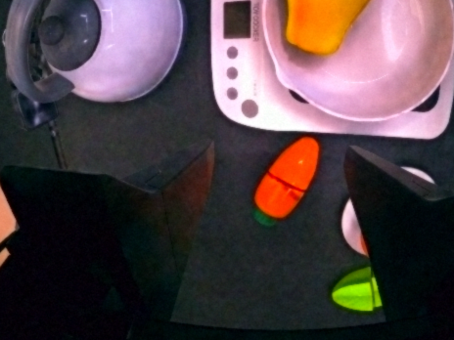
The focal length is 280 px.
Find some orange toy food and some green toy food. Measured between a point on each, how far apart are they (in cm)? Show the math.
Orange toy food: pixel (299, 176), depth ≈ 20.7 cm
Green toy food: pixel (349, 286), depth ≈ 24.9 cm
Difference across the image ≈ 13.6 cm
Depth difference = 24.9 − 20.7 = 4.2 cm
Straight-line distance = √(difference across the image² + depth difference²) = √(13.6² + 4.2²) = 14.2 cm
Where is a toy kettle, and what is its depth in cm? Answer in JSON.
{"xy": [146, 5], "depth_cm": 16.0}
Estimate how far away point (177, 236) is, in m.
0.076
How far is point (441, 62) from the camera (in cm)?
14.0
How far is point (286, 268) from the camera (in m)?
0.282
